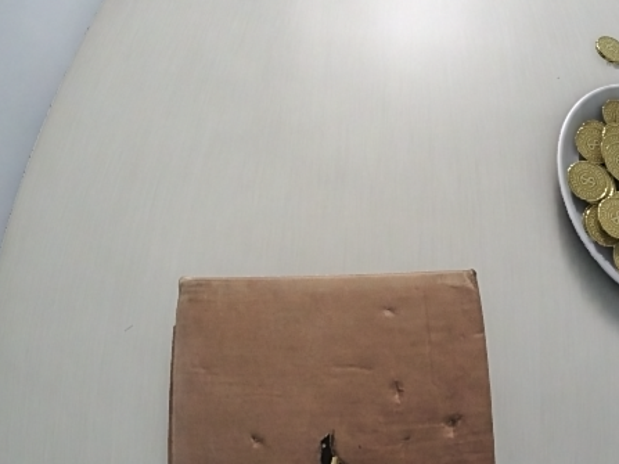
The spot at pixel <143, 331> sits 30.2 centimeters from the camera.
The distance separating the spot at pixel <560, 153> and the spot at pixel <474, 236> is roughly 9.2 centimeters.
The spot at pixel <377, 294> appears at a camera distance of 18.5 centimeters.
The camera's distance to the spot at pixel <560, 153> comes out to 28.8 centimeters.
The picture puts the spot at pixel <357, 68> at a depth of 36.0 centimeters.
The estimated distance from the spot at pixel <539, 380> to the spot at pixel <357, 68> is 28.2 centimeters.
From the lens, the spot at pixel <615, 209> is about 27.3 centimeters away.
